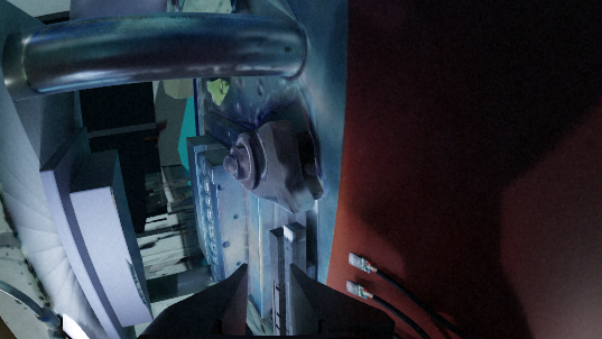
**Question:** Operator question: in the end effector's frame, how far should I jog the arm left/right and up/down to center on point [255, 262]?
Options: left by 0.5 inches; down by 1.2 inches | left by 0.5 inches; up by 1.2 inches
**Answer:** left by 0.5 inches; down by 1.2 inches

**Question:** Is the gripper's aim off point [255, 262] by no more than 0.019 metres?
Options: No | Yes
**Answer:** No

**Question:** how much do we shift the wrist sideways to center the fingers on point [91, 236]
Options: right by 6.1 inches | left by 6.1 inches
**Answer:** left by 6.1 inches

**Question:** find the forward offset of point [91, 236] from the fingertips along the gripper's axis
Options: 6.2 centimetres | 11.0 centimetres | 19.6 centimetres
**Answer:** 6.2 centimetres

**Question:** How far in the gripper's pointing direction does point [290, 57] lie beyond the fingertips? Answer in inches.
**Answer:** 0.7 inches.

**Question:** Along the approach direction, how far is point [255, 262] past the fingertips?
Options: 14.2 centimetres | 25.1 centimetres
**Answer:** 14.2 centimetres

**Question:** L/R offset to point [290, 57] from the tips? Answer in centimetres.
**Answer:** Right by 1.5 centimetres.

